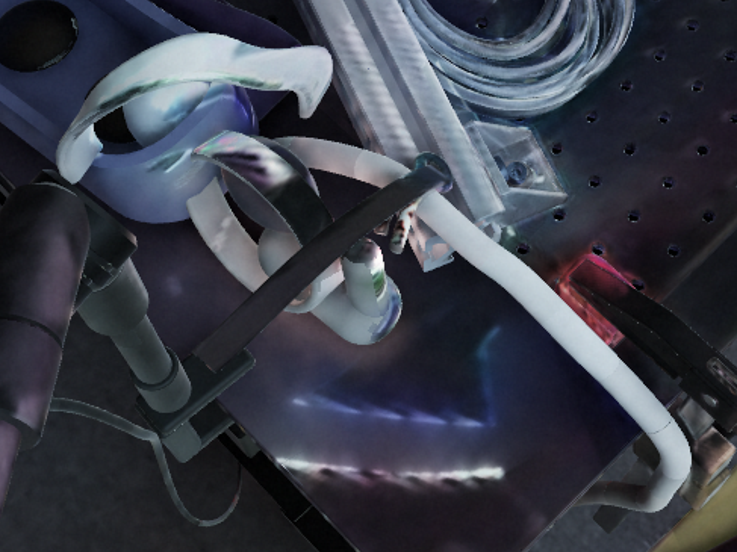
The distance from the camera to the spot at (609, 443) is 54.1 cm.
The straight-line distance between the spot at (709, 398) and the spot at (730, 129) is 14.9 cm.
Between the spot at (2, 407) and the spot at (138, 468), the distance is 110.3 cm.
From the camera's viewpoint, the farther of the spot at (730, 129) and the spot at (2, 407) is the spot at (730, 129).
The estimated distance from the spot at (253, 322) to the spot at (292, 495) is 82.3 cm.
Given the spot at (138, 468) and the spot at (253, 322), the farther one from the lens is the spot at (138, 468).
The camera sees the spot at (292, 495) at a depth of 124.2 cm.
